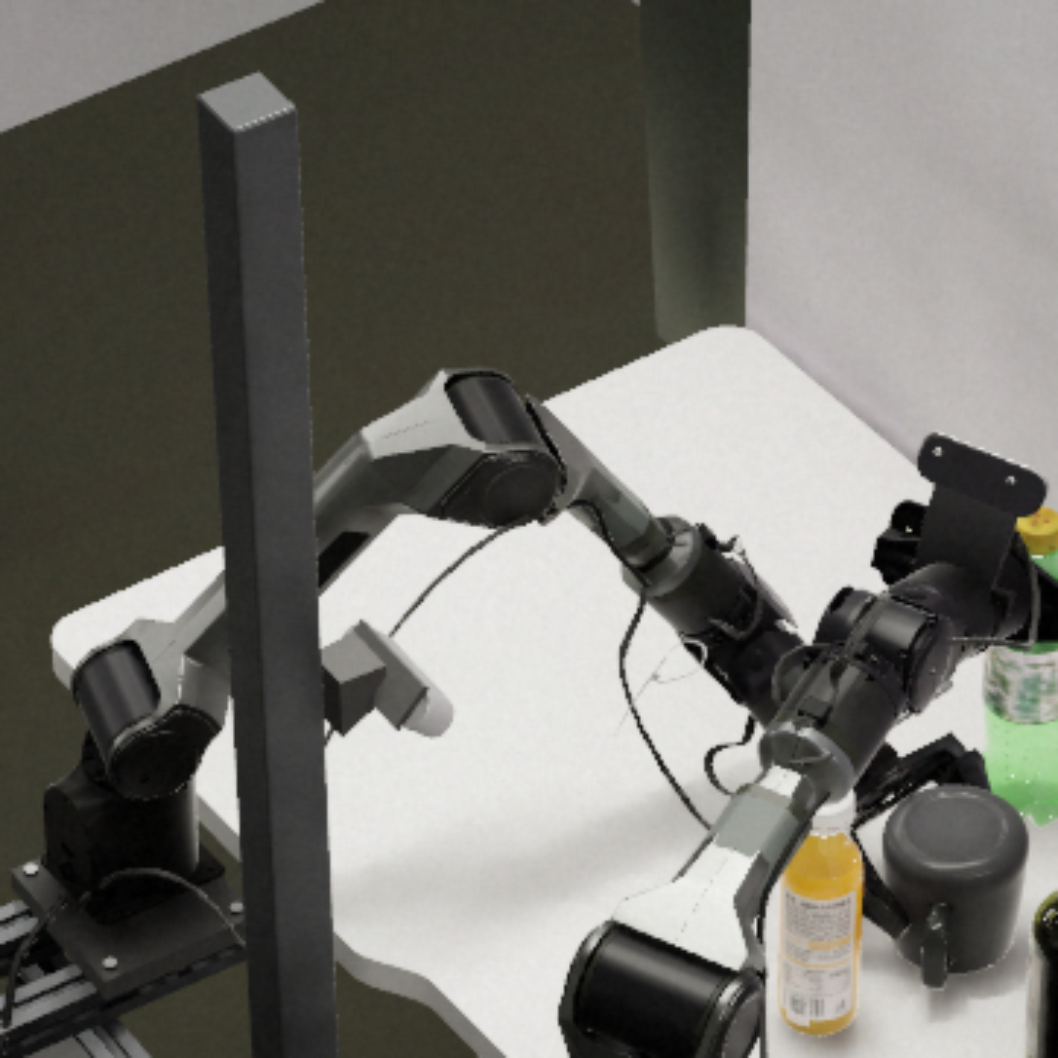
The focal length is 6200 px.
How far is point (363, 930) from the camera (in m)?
4.035
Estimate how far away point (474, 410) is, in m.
3.858
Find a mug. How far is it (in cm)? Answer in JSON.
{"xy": [948, 904], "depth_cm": 394.5}
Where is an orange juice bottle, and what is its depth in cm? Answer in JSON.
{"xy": [808, 974], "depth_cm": 391.5}
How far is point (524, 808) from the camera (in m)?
4.119
